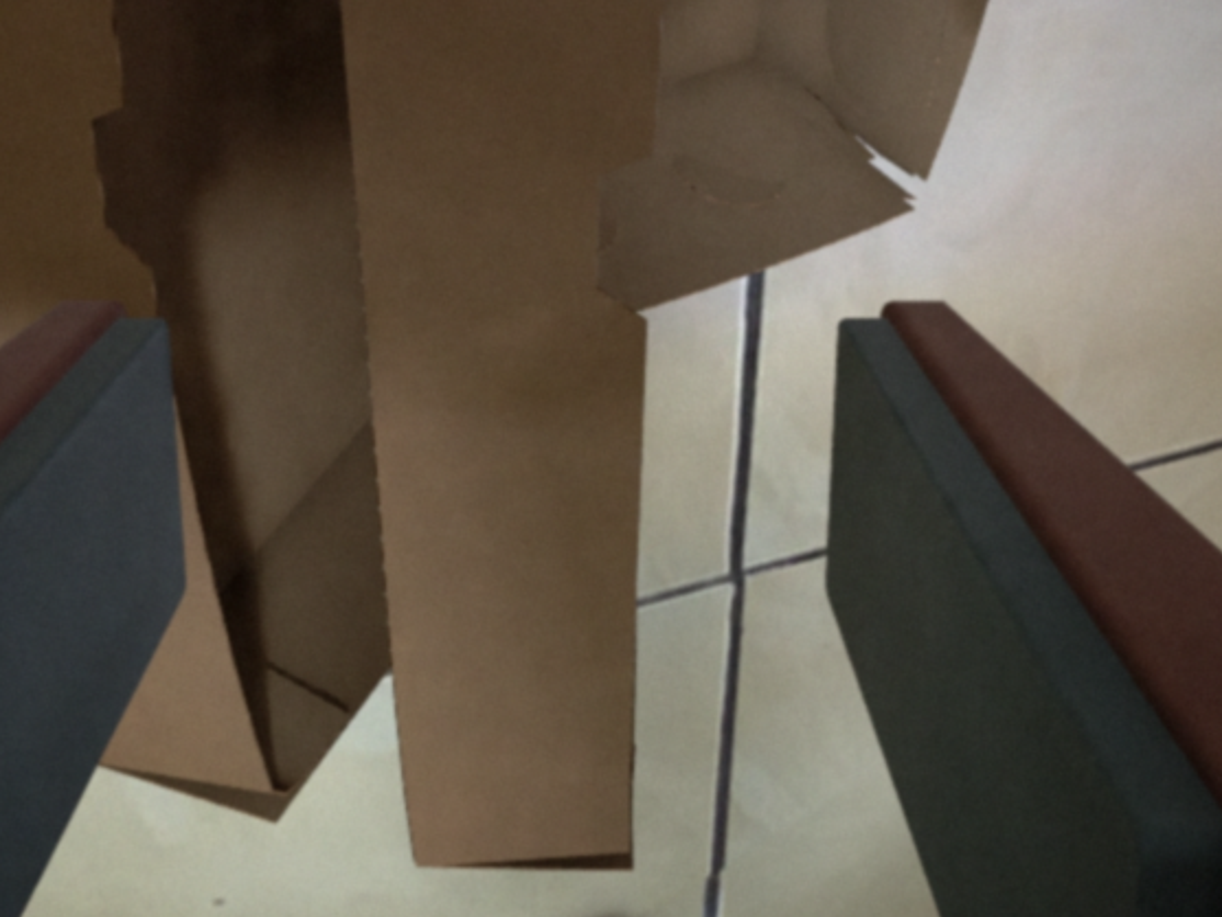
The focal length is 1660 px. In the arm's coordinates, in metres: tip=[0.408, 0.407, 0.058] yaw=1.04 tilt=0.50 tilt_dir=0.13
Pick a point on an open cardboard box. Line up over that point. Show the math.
Open cardboard box: pixel (536, 16)
Spot straight below the gripper: (385, 193)
Gap right in the image: about 0.011 m
Gap up in the image: about 0.017 m
Image right, in the arm's axes = (cos(yaw), sin(yaw)) = (cos(1.04), sin(1.04)) = (0.506, 0.862)
Image up, in the arm's axes = (-sin(yaw), cos(yaw)) = (-0.862, 0.506)
Move = gap right * image right + gap up * image up = 0.011 * (0.506, 0.862) + 0.017 * (-0.862, 0.506) = (-0.009, 0.018) m
New position = tip + move = (0.408, 0.407) + (-0.009, 0.018) = (0.399, 0.425) m
Distance to move = sqrt((-0.009)^2 + 0.018^2) = 0.02012 m
Lined up to begin with (within 0.02 m)? 0.02012 >= 0.02, so no
